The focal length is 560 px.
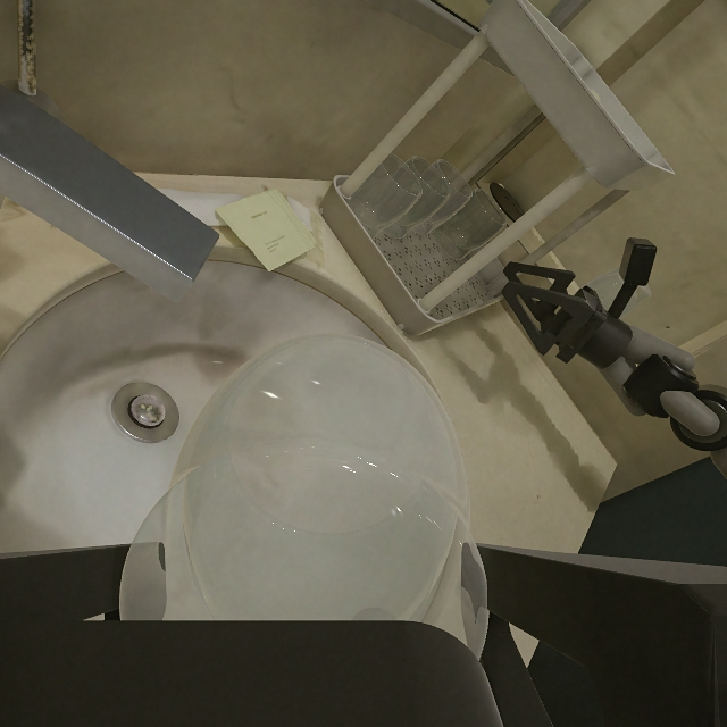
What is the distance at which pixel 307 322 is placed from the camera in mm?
628

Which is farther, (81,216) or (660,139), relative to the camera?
(660,139)

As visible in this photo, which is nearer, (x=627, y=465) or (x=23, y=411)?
(x=23, y=411)

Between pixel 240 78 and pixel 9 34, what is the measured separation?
176 mm

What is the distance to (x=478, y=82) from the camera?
2.325ft

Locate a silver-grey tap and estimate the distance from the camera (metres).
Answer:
(169, 241), 0.266 metres

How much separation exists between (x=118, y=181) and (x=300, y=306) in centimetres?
35.2

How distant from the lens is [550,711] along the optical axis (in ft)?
3.376

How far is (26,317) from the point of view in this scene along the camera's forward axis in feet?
1.123

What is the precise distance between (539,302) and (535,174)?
0.315 m

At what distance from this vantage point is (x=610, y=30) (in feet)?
2.292

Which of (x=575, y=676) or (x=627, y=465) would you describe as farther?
(x=575, y=676)

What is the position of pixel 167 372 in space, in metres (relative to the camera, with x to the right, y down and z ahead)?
(-0.200, 0.009, 0.574)

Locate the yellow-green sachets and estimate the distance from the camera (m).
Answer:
[264, 228], 0.526 m

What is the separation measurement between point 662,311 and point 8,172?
0.850 metres

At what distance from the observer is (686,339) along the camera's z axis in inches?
32.77

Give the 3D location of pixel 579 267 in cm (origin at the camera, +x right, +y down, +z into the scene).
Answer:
(34.2, -15.2, 88.9)

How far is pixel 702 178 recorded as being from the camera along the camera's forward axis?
0.776m

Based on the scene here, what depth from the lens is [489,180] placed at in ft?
2.825
